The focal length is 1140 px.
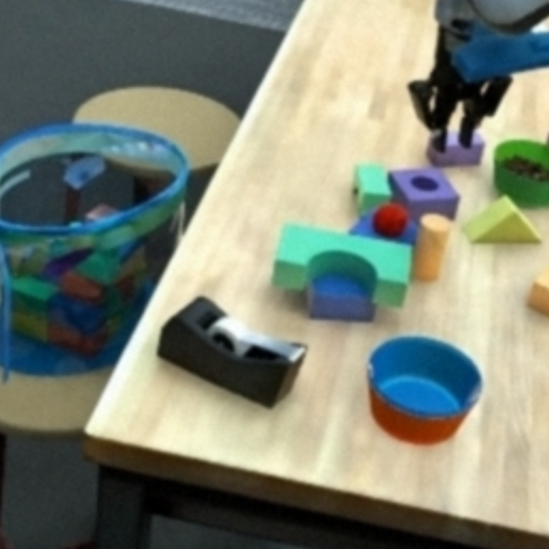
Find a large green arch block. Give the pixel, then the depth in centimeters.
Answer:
(384, 272), 127.2 centimeters

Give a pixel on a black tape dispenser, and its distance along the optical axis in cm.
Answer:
[181, 338], 119.6 cm

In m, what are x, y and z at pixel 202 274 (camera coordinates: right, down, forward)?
(-0.084, 0.000, 1.357)

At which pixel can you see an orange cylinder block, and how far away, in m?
(433,240), 1.359 m

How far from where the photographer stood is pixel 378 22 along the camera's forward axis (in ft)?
6.681

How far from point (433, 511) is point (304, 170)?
2.037ft

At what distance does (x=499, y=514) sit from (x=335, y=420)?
0.628ft

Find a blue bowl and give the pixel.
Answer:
(418,378)

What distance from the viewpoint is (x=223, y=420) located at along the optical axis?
1162 millimetres

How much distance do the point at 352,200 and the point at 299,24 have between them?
0.569 meters

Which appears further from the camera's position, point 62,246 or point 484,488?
point 62,246

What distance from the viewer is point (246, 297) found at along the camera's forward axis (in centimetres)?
133.0

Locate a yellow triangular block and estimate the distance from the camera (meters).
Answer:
(505, 215), 1.463 meters

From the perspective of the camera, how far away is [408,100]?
179.5 centimetres

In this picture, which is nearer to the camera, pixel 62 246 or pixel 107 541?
pixel 107 541

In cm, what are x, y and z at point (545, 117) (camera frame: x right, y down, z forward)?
(43.8, -25.3, 180.7)

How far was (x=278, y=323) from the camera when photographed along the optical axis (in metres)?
1.299

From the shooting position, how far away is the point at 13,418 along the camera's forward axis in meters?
1.566

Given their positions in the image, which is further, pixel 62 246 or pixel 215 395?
pixel 62 246

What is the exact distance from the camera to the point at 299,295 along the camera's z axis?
4.413 ft

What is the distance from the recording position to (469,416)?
120.7 cm

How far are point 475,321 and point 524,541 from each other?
1.057ft
